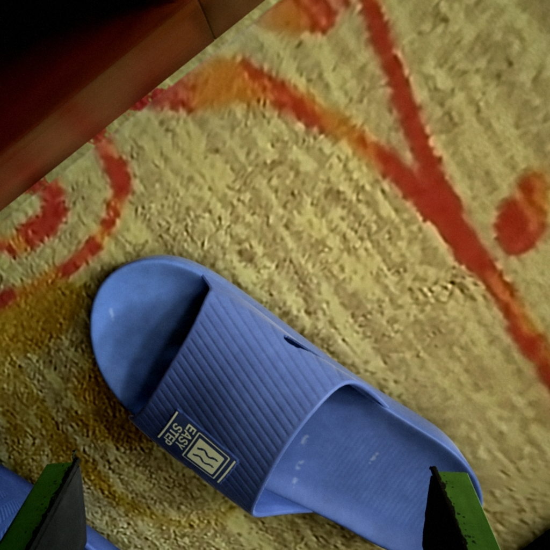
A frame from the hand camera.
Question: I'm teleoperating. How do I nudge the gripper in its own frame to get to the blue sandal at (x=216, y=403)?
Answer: The hand-frame displacement from the fingertips to the blue sandal at (x=216, y=403) is 2.8 centimeters to the left, 6.7 centimeters down and 14.7 centimeters forward.

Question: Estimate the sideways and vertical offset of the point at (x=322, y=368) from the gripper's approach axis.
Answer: To center the point at (x=322, y=368) on the tool axis, the gripper moves 3.1 centimeters to the right and 5.1 centimeters down.

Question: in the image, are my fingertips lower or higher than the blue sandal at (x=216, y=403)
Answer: The fingertips are lower in the image.

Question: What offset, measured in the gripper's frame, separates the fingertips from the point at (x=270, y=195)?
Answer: The move that takes the tool tip to the point at (x=270, y=195), in its own frame, is 0.1 centimeters to the right, 3.3 centimeters up and 23.2 centimeters forward.

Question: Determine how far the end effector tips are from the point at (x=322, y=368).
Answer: The gap between the jaw tips and the point at (x=322, y=368) is about 16.9 centimeters.

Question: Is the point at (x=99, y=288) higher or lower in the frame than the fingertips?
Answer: In the frame, the point at (x=99, y=288) appears higher than the fingertips.

